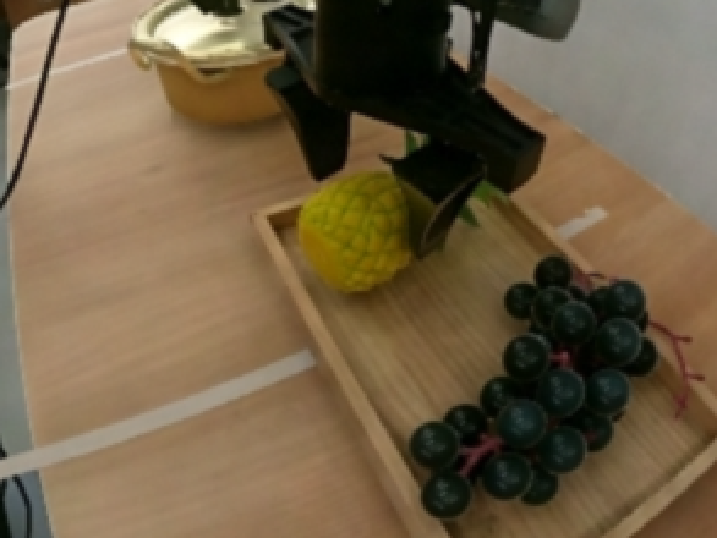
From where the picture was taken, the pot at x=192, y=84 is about 40.4 cm away.
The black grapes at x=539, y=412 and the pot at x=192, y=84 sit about 34.2 cm from each other.
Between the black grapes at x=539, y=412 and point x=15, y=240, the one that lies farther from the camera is point x=15, y=240.
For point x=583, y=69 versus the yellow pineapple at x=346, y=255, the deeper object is point x=583, y=69.
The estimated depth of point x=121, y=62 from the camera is 52.5 cm.
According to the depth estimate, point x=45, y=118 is 45.1 cm from the camera.
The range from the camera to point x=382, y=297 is 30.9 cm.
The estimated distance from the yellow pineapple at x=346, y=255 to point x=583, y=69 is 27.4 cm.
